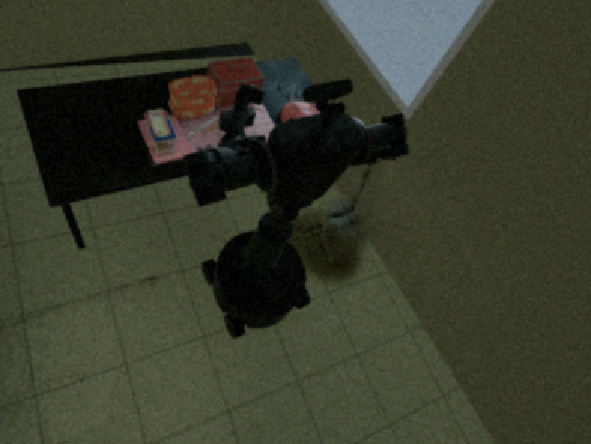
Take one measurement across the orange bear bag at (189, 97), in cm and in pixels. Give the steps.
Real size ≈ 22.6 cm
Endpoints: (170, 100), (216, 93)
Size in the image = √((216 - 170)² + (100 - 93)²) = 47 px
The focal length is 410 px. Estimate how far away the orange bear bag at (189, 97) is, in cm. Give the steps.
Depth = focal length · real size / size in the image = 410 · 22.6 / 47 = 197.1 cm
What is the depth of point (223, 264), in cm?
211.1
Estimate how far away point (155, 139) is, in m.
1.735
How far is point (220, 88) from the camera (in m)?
1.875
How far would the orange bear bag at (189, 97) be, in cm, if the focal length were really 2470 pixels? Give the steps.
Depth = focal length · real size / size in the image = 2470 · 22.6 / 47 = 1187.7 cm
